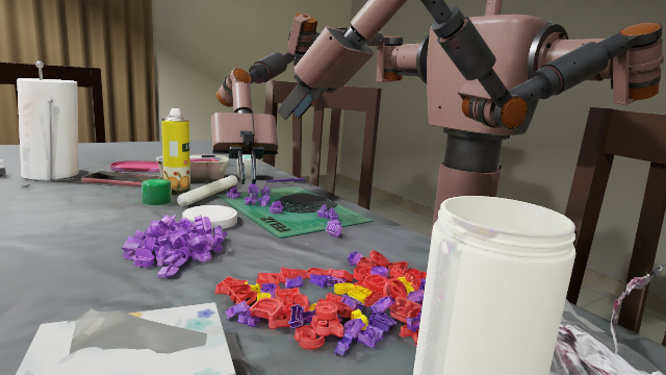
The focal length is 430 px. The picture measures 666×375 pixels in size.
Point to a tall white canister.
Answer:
(483,264)

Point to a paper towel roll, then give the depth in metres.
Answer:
(66,131), 1.019 metres

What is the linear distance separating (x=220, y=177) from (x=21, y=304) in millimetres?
654

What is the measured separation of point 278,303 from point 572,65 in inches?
28.64

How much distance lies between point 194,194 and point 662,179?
2.727 ft

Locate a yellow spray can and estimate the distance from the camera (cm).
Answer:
(173, 133), 93.8 cm

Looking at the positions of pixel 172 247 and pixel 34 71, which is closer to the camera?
pixel 172 247

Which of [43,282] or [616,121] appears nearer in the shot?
[43,282]

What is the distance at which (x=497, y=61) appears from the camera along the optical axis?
108.4cm

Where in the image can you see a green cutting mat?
[288,220]

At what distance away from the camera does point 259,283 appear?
0.574 m

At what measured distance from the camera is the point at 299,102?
0.718 metres

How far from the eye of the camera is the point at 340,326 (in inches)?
18.55

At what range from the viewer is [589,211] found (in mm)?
725

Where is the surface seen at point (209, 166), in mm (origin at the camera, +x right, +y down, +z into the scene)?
(-316, -55, 1100)

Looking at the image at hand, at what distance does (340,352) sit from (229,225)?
0.414 metres

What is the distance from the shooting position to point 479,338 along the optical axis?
0.956ft

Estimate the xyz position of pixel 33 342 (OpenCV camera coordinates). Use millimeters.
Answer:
(-245, 126, 351)

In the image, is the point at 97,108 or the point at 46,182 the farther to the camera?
the point at 97,108

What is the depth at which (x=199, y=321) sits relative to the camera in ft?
1.291

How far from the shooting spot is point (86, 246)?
67.3 cm
